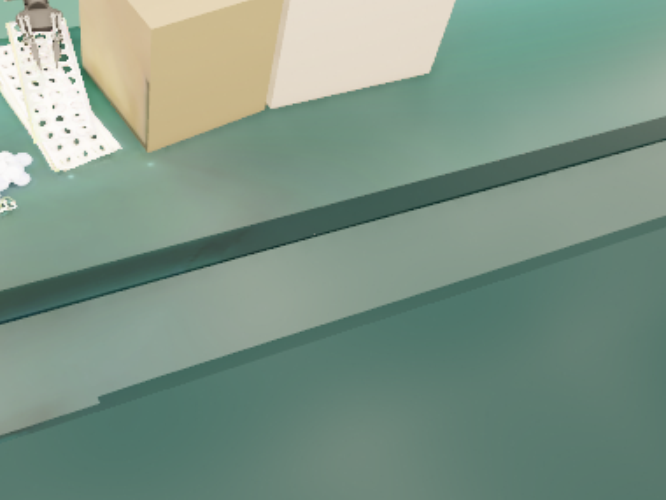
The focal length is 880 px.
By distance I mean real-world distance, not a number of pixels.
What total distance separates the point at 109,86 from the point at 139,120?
0.395 feet

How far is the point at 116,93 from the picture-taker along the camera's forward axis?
1.722 meters

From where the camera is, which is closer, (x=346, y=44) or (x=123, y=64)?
(x=123, y=64)

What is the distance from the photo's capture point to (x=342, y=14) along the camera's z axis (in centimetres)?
173.3

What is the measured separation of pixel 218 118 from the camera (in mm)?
1767

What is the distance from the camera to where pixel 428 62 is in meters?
1.983

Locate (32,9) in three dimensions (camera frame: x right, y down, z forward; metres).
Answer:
(-0.610, -0.485, 1.765)

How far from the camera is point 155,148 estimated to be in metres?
1.713

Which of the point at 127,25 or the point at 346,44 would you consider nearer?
the point at 127,25

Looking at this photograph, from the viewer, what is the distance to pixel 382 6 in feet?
5.803

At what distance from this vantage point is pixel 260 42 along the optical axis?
1677 millimetres

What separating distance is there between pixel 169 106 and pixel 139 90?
2.44 inches

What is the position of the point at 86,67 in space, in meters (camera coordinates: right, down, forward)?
(-0.511, -0.375, 1.802)

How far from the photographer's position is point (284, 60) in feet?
5.755

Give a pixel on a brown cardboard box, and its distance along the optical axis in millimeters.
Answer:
(170, 25), 1498 millimeters

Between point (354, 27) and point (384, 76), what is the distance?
0.194 metres

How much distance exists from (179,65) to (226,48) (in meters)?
0.100
